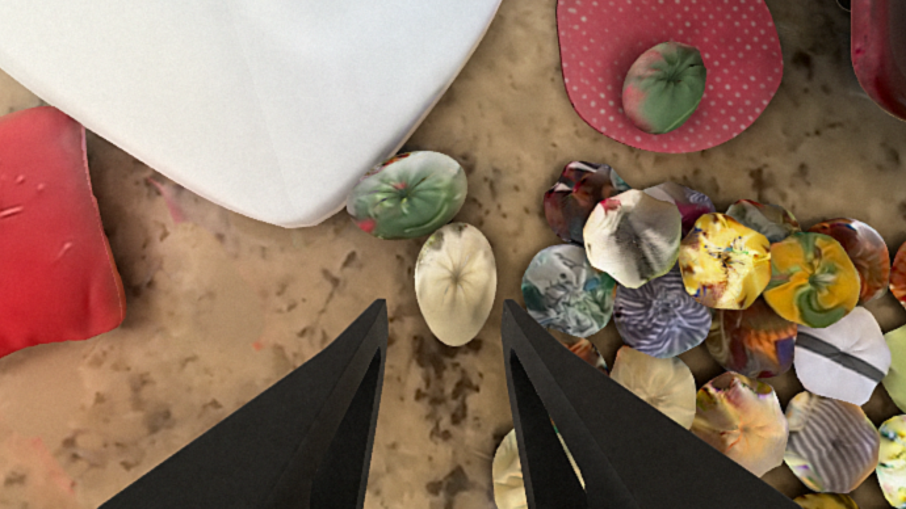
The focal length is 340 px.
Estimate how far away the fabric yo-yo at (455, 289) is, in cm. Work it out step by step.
Real span ≈ 4.5 cm
Edges: (455, 223), (455, 346)
Span in the image = 346 - 223 = 123 px
Depth = focal length · real span / span in the image = 340 · 4.5 / 123 = 12.4 cm
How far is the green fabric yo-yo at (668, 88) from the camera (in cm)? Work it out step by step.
Real span ≈ 3.1 cm
Edges: (627, 72), (699, 101)
Span in the image = √((699 - 627)² + (101 - 72)²) = 78 px
Depth = focal length · real span / span in the image = 340 · 3.1 / 78 = 13.5 cm
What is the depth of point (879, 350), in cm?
13.2
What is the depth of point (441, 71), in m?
0.132
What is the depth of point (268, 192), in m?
0.119
